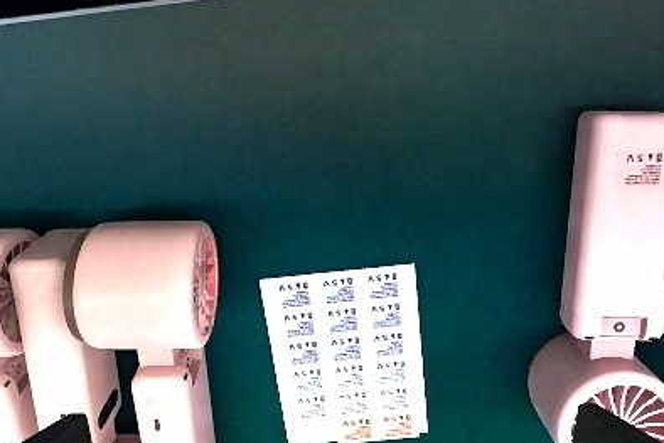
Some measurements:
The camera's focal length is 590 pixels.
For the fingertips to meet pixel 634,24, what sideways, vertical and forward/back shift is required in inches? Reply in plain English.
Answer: Estimate: 5.5 inches right, 2.2 inches up and 7.7 inches forward.
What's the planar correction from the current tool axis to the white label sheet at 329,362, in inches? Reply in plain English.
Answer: To line the gripper up with the white label sheet at 329,362 in its own frame, it should move 0.2 inches left and 5.1 inches down.
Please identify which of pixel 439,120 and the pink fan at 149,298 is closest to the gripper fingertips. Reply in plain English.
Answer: I'd say the pink fan at 149,298.
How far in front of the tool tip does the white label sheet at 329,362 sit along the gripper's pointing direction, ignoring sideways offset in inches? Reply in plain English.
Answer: About 7.6 inches.
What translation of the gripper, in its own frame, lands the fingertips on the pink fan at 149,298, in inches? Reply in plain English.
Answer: In gripper coordinates, the offset from the fingertips to the pink fan at 149,298 is 3.2 inches left, 2.1 inches down and 5.4 inches forward.
